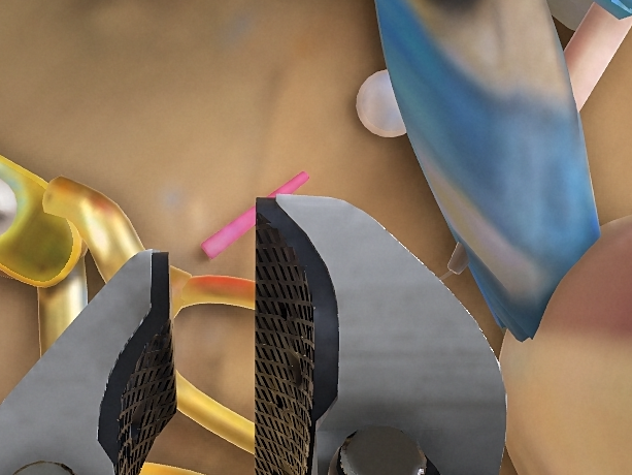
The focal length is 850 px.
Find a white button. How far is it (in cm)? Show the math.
Pixel: (380, 93)
Opposite edges: (368, 77), (386, 137)
Apparent size = sqrt((386 - 368)^2 + (137 - 77)^2) = 63 px
Actual size: about 1.4 cm
Depth = focal length * actual size / apparent size = 850 * 1.4 / 63 = 18.9 cm
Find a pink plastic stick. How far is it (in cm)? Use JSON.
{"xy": [235, 228], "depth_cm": 18.4}
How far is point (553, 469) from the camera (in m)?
0.156
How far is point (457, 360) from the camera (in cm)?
8.5
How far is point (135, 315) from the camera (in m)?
0.111
